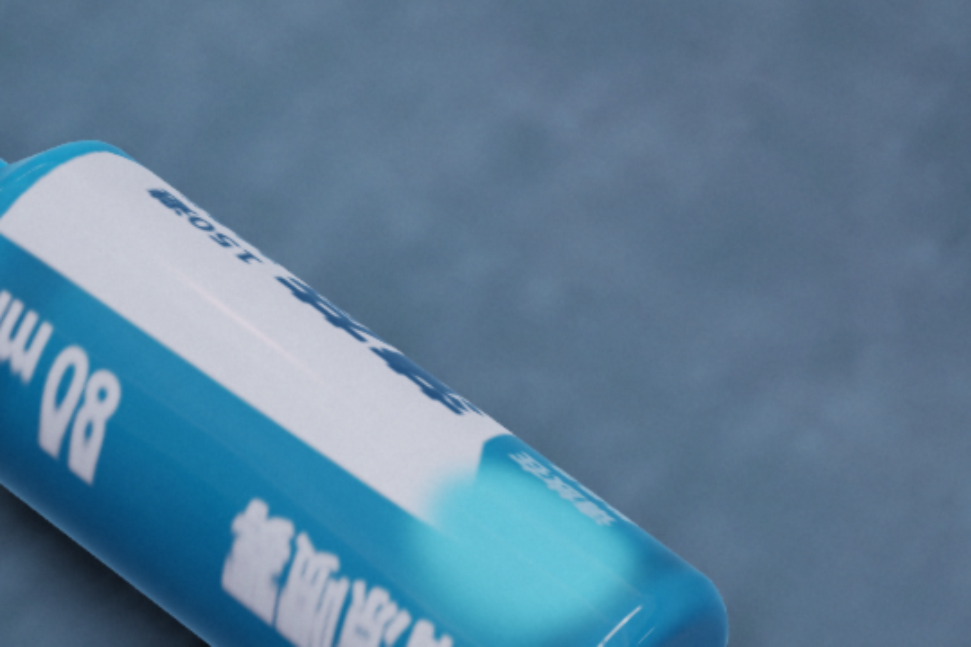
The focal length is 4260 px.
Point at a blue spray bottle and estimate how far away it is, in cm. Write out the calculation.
Location: (385, 471)
Opposite edges: (188, 627), (392, 346)
Span in pixels = √((392 − 188)² + (627 − 346)²) = 347 px
True span ≈ 4.3 cm
Distance = focal length × true span ÷ span in pixels = 4260 × 4.3 ÷ 347 = 52.8 cm
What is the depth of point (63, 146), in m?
0.55
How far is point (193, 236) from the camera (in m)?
0.54
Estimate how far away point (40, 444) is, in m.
0.53
